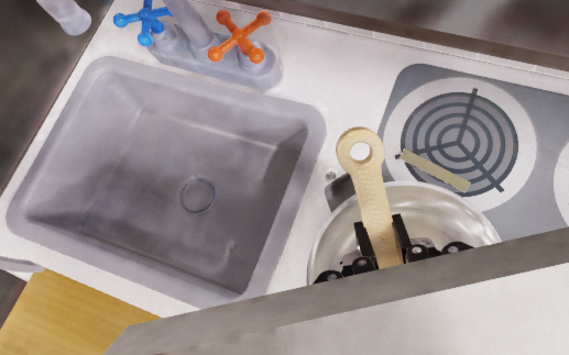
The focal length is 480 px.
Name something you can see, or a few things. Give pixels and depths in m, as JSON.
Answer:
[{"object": "blue tap handle", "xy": [146, 37], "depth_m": 0.402}, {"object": "flat bar", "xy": [463, 187], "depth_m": 0.356}, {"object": "sink basin", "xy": [154, 139], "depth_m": 0.526}, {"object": "wooden spoon", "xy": [363, 169], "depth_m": 0.273}, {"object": "cross-shaped tap handle", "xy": [255, 54], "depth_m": 0.370}]

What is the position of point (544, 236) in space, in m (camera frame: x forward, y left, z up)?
(0.106, -0.059, -0.014)

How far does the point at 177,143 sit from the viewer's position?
517 mm

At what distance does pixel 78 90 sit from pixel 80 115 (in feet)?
0.081

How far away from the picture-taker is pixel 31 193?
0.451 meters

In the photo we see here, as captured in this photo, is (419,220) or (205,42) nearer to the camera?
(419,220)

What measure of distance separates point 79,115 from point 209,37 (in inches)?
6.19

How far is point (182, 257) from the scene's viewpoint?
0.474 meters

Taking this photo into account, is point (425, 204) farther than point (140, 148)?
No

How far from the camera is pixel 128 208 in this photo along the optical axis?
0.506 meters

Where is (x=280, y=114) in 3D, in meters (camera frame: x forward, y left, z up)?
(0.416, 0.003, 0.054)

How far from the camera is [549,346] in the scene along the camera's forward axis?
0.305 feet

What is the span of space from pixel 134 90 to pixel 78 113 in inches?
2.33

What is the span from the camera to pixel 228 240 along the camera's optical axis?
1.535ft

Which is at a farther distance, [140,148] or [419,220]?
[140,148]

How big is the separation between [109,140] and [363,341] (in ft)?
1.534

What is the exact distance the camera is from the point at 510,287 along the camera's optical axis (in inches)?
3.61

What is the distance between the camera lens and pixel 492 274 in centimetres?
9.4
